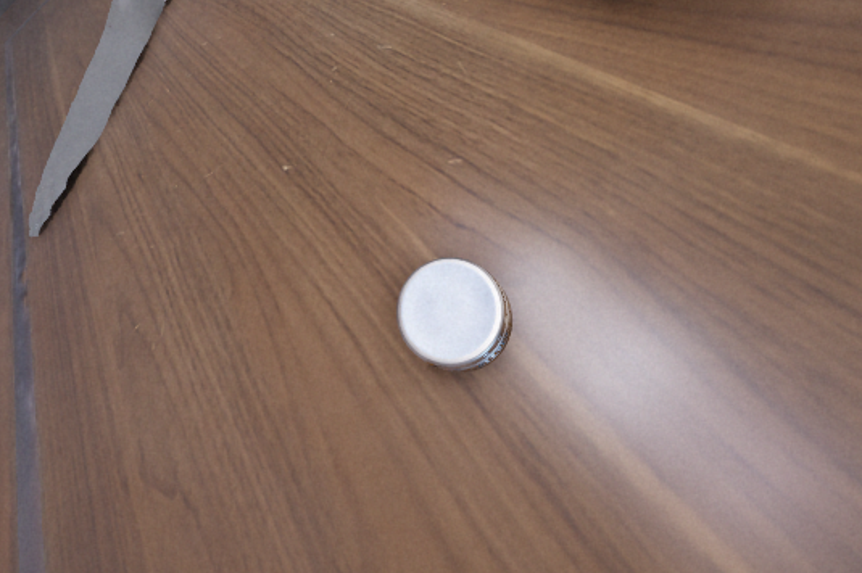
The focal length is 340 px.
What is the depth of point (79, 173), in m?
0.304
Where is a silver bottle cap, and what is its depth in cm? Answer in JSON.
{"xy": [451, 296], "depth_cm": 11.5}
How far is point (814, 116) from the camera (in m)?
0.110
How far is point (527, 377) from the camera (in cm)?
11.4
